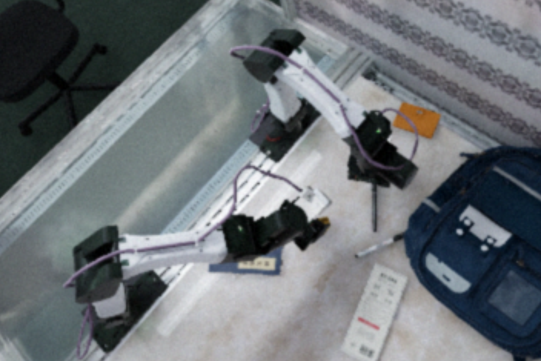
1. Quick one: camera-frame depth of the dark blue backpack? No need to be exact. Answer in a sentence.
In camera coordinates, the dark blue backpack has a depth of 38 in.
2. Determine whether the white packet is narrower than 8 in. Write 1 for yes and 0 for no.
1
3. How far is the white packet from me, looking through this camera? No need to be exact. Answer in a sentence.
The photo places the white packet at a depth of 38 in.
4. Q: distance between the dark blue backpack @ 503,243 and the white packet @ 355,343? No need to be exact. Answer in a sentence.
The direct distance between the dark blue backpack @ 503,243 and the white packet @ 355,343 works out to 15 in.
